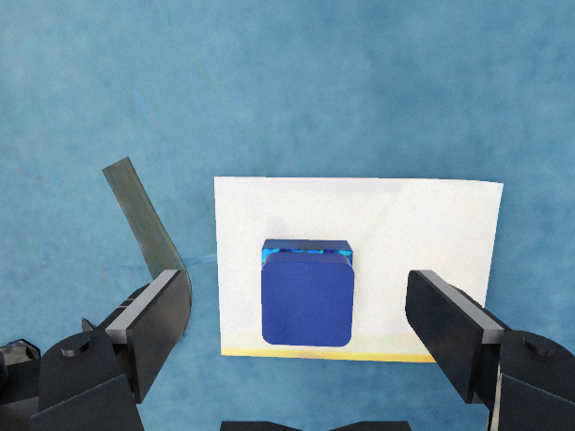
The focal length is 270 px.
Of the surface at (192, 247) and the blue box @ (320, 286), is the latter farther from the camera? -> No.
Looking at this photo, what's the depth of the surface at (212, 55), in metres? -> 0.185 m.
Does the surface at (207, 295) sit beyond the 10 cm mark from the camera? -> Yes.
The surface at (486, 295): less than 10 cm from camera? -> No.
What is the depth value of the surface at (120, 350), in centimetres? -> 6.6 cm.
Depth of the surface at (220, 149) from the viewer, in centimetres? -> 20.0 cm.
